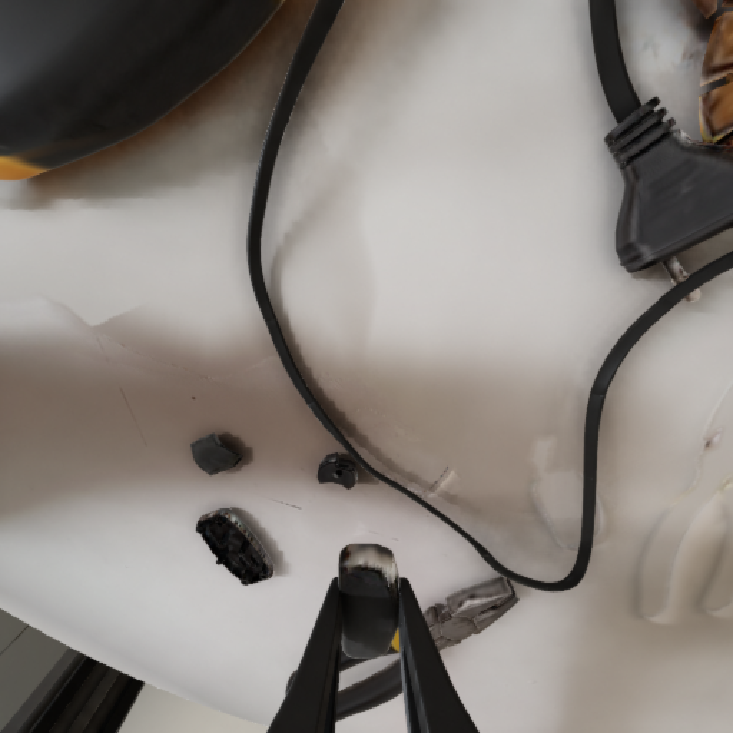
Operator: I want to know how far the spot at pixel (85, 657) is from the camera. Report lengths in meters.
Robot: 0.344m
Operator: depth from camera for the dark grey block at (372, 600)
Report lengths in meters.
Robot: 0.084m
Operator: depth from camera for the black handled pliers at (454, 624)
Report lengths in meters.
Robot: 0.143m
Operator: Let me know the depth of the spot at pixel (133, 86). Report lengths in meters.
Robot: 0.067m
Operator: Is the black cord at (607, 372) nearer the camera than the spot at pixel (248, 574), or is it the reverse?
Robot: the black cord at (607, 372)
